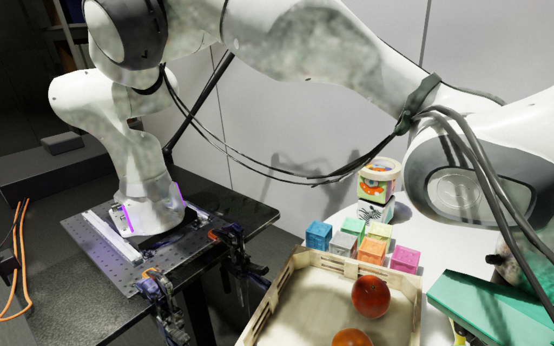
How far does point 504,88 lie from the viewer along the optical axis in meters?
0.956

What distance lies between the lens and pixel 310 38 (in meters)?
0.277

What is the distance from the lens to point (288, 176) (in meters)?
1.782

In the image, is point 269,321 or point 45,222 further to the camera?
point 45,222

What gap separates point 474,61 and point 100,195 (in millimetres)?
1349

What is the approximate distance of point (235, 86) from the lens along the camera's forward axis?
5.851ft

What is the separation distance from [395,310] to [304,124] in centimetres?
109.5

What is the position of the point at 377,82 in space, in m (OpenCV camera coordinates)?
(0.117, -0.106, 0.347)

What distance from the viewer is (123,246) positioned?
743 millimetres

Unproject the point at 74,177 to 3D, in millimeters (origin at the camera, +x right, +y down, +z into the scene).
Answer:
(-755, 17, 1107)

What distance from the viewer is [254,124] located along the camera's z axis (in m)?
1.798

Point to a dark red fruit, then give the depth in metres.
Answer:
(370, 300), 0.544 metres

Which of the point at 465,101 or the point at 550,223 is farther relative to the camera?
the point at 465,101

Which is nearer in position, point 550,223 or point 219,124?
point 550,223

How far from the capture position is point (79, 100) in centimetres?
56.2

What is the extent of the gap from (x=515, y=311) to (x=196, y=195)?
0.894 meters

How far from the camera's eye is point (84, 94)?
0.564 meters

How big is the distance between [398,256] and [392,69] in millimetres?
467
